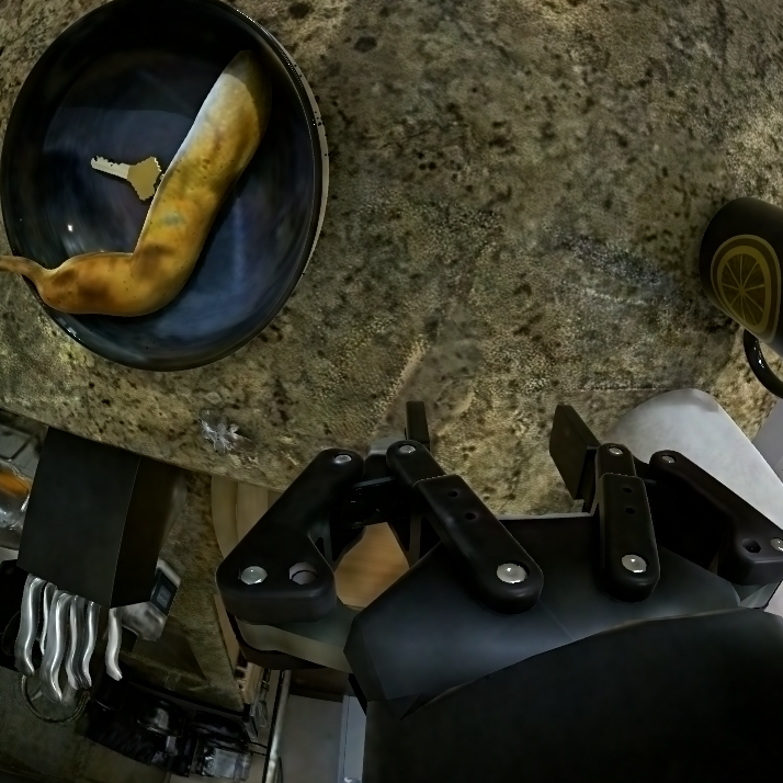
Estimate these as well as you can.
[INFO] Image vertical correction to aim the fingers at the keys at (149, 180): Up
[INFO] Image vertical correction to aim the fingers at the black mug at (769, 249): Up
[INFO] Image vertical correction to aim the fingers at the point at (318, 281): Up
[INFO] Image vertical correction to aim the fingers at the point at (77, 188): Up
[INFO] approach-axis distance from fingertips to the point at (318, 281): 9 cm
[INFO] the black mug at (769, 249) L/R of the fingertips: Right
